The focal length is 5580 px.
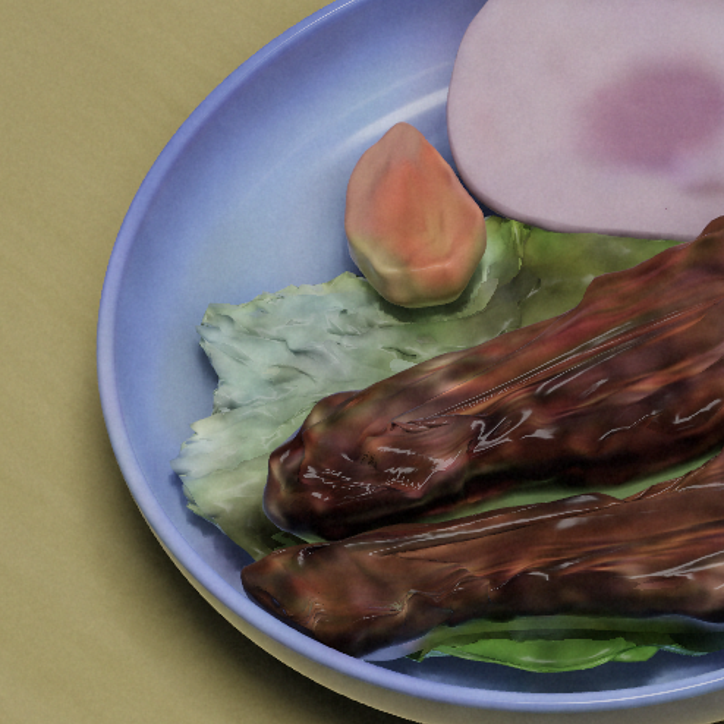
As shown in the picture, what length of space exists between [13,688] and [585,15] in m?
0.20

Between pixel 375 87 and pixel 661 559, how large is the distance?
6.50 inches

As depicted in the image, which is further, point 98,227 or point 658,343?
point 98,227

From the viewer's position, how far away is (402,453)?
116.1cm

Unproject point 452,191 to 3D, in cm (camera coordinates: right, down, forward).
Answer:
(2.0, -3.7, 122.5)

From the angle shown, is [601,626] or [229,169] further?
[229,169]

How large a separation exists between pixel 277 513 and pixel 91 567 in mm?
56

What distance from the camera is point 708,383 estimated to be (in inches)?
45.94

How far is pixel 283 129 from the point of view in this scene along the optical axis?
1251 millimetres

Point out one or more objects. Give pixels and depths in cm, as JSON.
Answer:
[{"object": "rib", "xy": [644, 557], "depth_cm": 114.5}]

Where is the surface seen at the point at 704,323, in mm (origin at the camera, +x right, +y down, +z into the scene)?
(72, -8, 1177)

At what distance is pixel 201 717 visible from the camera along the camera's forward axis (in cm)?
117.5

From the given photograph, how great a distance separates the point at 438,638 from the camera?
1.16 meters

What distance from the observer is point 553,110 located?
1241 millimetres

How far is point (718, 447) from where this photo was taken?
117.0cm

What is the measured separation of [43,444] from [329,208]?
0.280ft

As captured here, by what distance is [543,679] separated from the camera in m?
1.17
